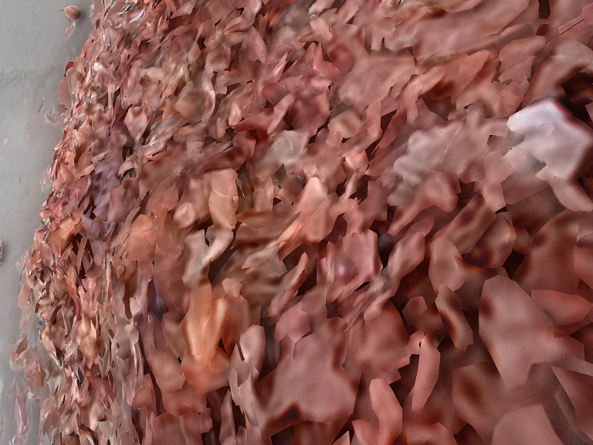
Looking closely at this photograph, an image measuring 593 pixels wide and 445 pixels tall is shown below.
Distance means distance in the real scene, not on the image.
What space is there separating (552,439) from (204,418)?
0.313ft

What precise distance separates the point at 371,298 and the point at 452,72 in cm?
7.4

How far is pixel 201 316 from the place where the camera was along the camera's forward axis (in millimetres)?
139

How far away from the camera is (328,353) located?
0.358 ft

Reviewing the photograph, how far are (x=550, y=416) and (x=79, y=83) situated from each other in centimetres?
34.9

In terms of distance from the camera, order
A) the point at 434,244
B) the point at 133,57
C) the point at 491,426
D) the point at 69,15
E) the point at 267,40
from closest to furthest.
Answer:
1. the point at 491,426
2. the point at 434,244
3. the point at 267,40
4. the point at 133,57
5. the point at 69,15

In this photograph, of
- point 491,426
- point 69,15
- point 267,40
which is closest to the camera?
point 491,426

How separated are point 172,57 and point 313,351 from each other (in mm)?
175

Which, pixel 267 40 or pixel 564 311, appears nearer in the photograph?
pixel 564 311

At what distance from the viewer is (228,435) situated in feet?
0.399

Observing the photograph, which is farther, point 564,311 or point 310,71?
point 310,71

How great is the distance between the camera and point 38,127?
0.379 meters

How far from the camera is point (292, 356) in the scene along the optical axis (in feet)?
0.376

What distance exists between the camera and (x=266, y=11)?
193mm

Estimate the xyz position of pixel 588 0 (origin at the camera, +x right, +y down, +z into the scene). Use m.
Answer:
(0.076, -0.058, 0.110)

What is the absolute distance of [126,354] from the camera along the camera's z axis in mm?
162

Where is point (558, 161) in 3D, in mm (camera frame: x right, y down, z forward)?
(54, -13, 87)

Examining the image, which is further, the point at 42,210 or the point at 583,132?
the point at 42,210

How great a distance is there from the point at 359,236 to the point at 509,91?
0.056 meters

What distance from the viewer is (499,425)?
0.071m

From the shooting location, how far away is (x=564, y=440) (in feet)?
0.216

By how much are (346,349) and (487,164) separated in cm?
5.8

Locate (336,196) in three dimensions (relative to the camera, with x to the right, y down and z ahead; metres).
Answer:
(0.014, -0.009, 0.146)
